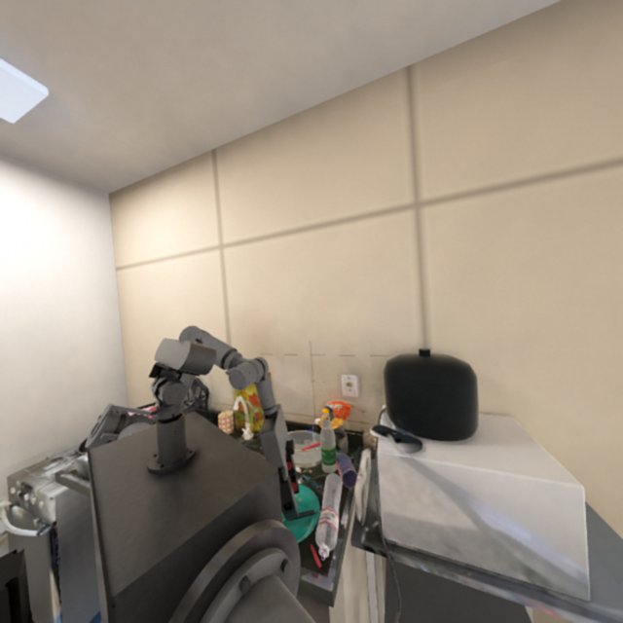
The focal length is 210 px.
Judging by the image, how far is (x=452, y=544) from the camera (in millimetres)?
606

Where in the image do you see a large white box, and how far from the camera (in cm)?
[473,497], 58.4 cm

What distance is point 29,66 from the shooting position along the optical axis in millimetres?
830

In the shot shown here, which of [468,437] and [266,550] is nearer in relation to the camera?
[266,550]

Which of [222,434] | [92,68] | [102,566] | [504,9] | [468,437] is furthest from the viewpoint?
[92,68]

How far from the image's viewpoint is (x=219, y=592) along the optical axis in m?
0.202

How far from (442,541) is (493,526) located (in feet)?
0.481

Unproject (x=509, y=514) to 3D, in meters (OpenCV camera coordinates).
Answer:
(0.513, 0.526, 0.556)

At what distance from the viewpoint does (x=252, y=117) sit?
1.108 metres

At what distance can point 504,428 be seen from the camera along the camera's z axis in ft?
2.442

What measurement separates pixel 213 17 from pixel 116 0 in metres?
0.287

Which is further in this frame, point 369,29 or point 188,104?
point 188,104

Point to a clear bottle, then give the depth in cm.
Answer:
(330,499), 70.9 cm

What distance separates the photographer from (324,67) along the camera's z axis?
902 millimetres

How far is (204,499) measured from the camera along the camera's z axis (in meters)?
0.267

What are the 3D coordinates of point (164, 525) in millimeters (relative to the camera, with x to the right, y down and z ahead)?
(-162, 236, 237)

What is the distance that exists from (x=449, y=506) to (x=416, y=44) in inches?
63.58

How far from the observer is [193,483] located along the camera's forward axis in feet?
0.966

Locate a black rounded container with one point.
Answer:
(437,409)

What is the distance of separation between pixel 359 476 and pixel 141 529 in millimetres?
775
